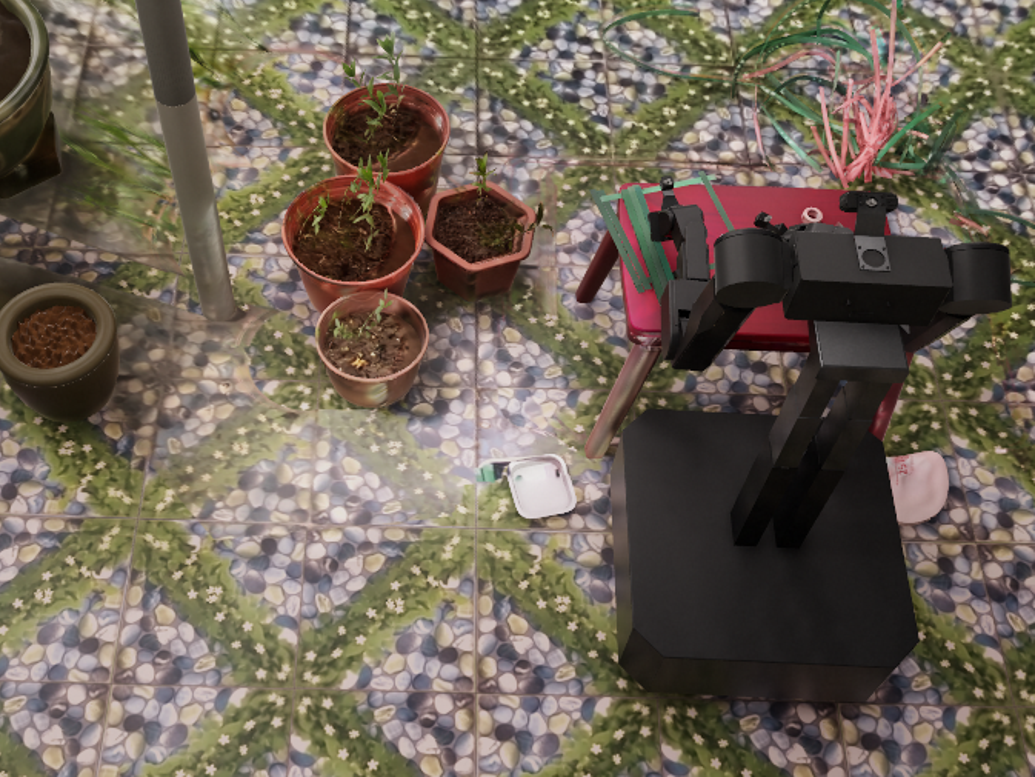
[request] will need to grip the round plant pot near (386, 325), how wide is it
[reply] 28 cm
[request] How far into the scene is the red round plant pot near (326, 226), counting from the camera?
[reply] 338 cm
